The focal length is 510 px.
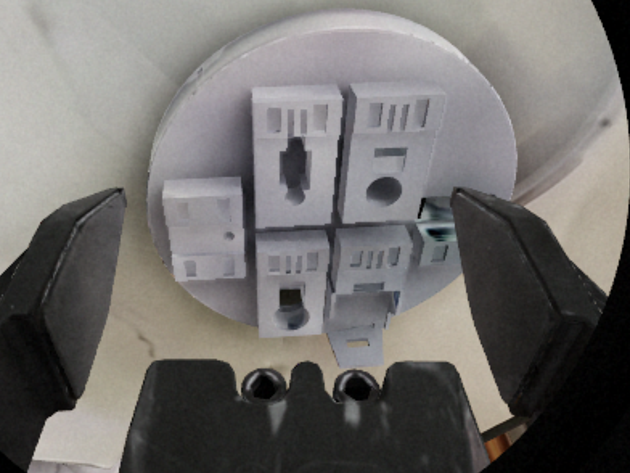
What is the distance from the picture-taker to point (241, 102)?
0.404 ft

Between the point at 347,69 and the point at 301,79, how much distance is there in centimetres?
1.1

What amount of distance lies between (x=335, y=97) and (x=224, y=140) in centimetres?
3.1

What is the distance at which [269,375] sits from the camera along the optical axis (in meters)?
0.058

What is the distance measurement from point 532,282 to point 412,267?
0.244 feet

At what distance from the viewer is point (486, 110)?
136mm

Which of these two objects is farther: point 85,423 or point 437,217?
point 85,423

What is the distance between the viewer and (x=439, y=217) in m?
0.158

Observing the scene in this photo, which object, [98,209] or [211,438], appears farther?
[98,209]

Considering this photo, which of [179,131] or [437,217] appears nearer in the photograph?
[179,131]

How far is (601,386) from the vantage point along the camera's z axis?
1.6 cm

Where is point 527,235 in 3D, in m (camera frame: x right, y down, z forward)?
(0.040, 0.000, 0.102)

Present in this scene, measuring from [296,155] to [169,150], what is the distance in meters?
0.033

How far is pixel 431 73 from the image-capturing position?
0.127 m

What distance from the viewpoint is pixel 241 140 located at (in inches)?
5.11

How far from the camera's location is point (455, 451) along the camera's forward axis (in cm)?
5.2

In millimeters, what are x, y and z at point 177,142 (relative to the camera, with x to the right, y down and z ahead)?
(-35, -24, 127)
